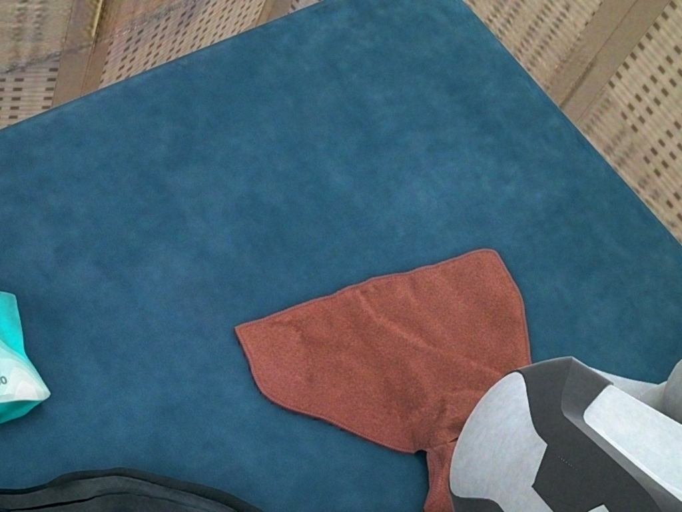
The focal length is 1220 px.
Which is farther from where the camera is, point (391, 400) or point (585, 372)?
point (391, 400)

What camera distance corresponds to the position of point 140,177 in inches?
38.58

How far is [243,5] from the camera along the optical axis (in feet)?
6.14

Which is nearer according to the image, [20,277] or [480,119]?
[20,277]

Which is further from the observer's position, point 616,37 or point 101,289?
point 616,37

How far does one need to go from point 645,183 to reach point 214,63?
74.8 cm

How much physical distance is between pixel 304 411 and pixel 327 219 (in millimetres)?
182

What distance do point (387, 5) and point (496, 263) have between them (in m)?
0.29

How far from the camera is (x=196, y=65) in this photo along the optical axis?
105.9 cm

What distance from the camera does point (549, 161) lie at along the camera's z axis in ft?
3.72

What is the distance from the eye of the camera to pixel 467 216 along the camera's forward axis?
1.07 m

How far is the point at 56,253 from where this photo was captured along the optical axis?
0.92m

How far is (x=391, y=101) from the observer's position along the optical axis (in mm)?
1110

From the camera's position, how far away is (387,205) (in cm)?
104.5

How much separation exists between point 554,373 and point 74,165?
0.54 metres

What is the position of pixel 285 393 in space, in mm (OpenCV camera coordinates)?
(-42, 103, 913)

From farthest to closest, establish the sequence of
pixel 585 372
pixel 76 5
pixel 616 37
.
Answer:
pixel 616 37, pixel 76 5, pixel 585 372

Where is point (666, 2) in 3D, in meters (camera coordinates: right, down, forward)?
(0.392, -0.305, 1.468)

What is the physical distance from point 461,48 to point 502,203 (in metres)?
0.18

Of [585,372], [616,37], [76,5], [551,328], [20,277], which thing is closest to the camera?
[585,372]

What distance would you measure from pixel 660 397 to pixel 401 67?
569 mm

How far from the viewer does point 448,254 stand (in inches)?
40.86

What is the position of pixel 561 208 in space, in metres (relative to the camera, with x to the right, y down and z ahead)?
(0.200, -0.043, 1.107)
